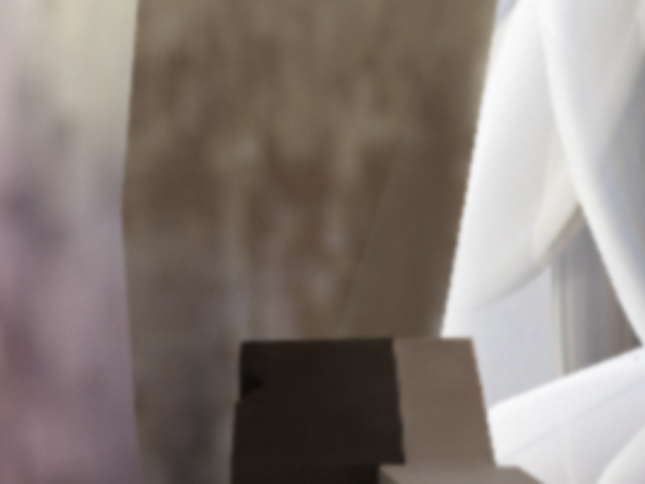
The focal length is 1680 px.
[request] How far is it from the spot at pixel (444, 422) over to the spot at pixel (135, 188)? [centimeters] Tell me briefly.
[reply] About 2.2 cm apart.
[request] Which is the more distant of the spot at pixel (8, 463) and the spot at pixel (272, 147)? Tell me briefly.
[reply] Farther: the spot at pixel (272, 147)
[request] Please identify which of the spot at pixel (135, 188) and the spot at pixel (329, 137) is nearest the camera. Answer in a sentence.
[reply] The spot at pixel (135, 188) is in front.
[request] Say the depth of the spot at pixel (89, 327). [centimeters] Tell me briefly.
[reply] 8.6 cm or so.
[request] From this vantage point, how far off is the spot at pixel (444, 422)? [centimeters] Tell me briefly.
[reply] 9.4 cm.
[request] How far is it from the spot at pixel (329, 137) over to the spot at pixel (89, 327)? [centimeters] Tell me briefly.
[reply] Close to 7.3 cm.
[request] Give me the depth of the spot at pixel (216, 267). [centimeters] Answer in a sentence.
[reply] It's roughly 11.0 cm from the lens.
